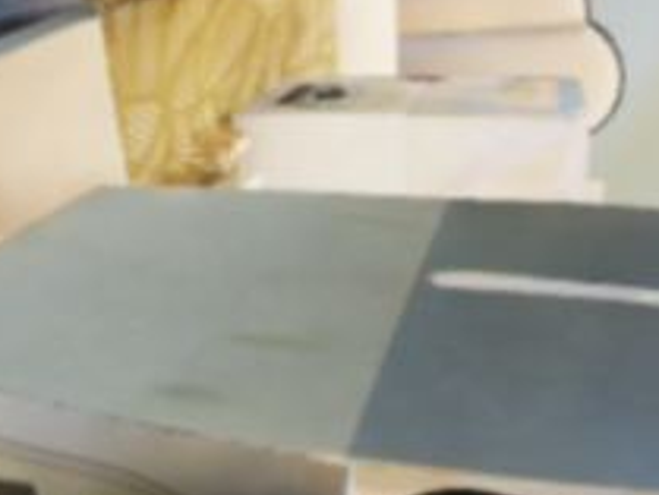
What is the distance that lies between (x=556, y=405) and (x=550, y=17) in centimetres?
107.4

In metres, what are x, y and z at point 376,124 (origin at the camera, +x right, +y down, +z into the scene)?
(0.026, -0.070, 0.403)

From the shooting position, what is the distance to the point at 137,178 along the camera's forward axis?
330mm

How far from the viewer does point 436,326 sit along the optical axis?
11.2 centimetres

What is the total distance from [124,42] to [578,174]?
0.25 meters

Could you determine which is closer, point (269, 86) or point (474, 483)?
point (474, 483)

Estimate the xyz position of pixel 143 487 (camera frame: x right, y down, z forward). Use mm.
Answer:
(-28, 35, 100)

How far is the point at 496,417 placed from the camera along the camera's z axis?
0.09 m

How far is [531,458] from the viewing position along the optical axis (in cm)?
8.1

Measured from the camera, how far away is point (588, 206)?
0.535ft

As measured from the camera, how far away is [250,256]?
143mm

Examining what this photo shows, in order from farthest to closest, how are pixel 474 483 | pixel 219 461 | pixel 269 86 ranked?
pixel 269 86, pixel 474 483, pixel 219 461

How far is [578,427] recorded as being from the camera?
8.6 cm

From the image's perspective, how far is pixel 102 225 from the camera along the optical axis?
0.552 feet

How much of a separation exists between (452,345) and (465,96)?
34.2 cm

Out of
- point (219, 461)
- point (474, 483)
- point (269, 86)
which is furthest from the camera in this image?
point (269, 86)

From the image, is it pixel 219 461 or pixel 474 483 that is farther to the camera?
pixel 474 483

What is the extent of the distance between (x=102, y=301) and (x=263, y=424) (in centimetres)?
5.1

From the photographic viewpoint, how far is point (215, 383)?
0.330 ft

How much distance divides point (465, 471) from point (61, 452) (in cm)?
6.2

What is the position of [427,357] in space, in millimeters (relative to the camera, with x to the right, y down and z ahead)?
(14, 16, 103)
